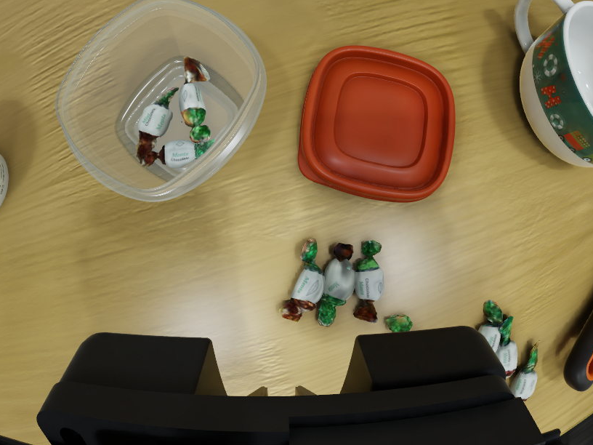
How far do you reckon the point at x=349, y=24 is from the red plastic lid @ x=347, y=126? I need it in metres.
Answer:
~0.090 metres.
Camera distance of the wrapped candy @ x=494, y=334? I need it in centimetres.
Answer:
~25.0 centimetres.
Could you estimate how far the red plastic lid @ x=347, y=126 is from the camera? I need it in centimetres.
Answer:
~26.3 centimetres.
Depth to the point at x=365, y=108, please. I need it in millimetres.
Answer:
~264 millimetres.
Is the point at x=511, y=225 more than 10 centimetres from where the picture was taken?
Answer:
Yes.
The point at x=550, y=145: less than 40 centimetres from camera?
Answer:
Yes.
